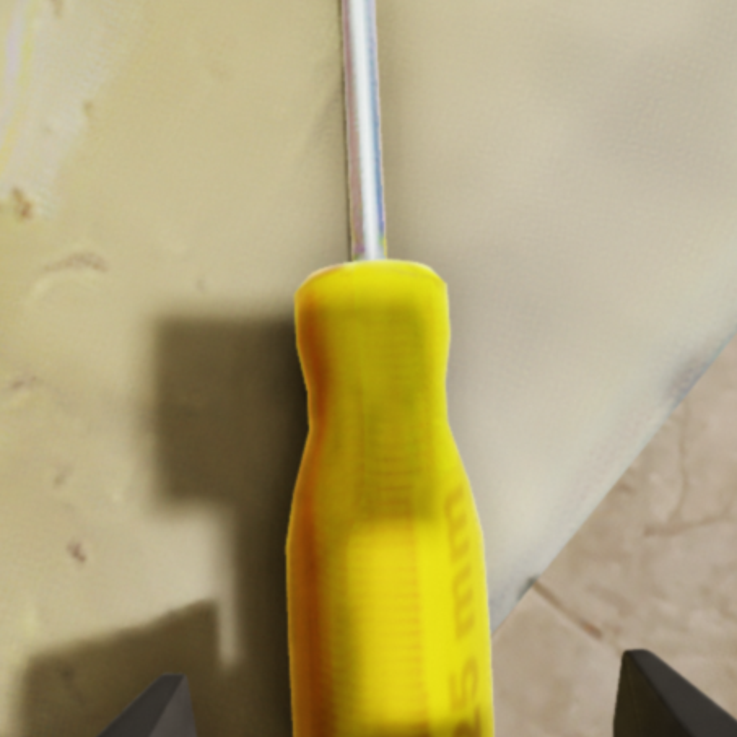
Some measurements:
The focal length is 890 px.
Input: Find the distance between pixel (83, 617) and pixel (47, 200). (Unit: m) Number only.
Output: 0.072
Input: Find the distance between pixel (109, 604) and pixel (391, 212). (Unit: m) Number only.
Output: 0.081
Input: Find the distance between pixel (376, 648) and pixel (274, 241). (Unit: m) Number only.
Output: 0.073
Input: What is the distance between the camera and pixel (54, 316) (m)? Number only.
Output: 0.156
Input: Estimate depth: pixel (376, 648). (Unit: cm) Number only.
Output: 11.7
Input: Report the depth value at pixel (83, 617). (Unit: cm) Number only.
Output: 14.6
